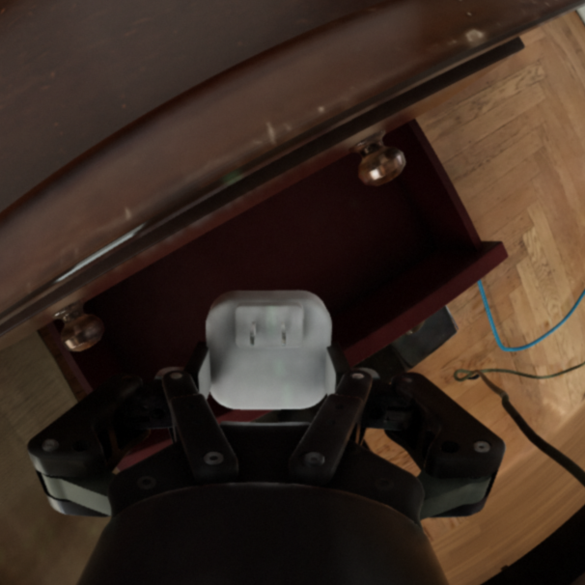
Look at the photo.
Q1. I'd like the distance from the camera to the surface at <420, 460>. (in inches)
A1. The surface at <420, 460> sits about 4.9 inches away.

Q2. The surface at <360, 254> is less than 31 inches from camera, true?
A2. yes

Q3. Is the white power adapter @ <255, 362> less than 4.1 inches away from where the picture was taken?
A3. no

